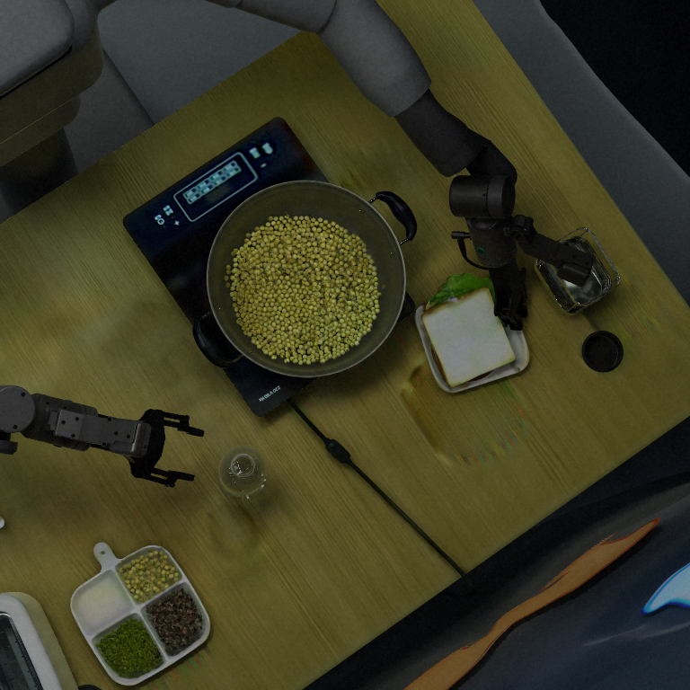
Operator: Report the point-to-point distance between the reddish-brown beans at (170,606) and the sandwich at (451,336).
Robot: The vector from the reddish-brown beans at (170,606) to the sandwich at (451,336) has a length of 1.8 feet.
Operator: the spot at (658,232) further than 14 feet from cam
Reply YES or NO.
Robot: NO
Operator: Depth estimate for the white divided dish at (90,598), please.
Robot: From the lens, the white divided dish at (90,598) is about 7.8 feet away.
Operator: I'd like the distance from the camera to the sandwich at (451,336).
Robot: The sandwich at (451,336) lies at roughly 8.0 feet from the camera.
Operator: Which is more close to camera, the spot at (661,216) or the metal pot at (228,236)?
Robot: Comparing how far the spot at (661,216) and the metal pot at (228,236) are from the camera, the nearer is the metal pot at (228,236).
Operator: The reddish-brown beans at (170,606) is how far from the camera?
Robot: Relative to the camera, the reddish-brown beans at (170,606) sits at a depth of 7.8 feet.
Operator: Can you tell how much farther the camera is from the spot at (203,59) than from the spot at (190,586)?
Robot: The range offset of the spot at (203,59) beyond the spot at (190,586) is 3.0 feet.
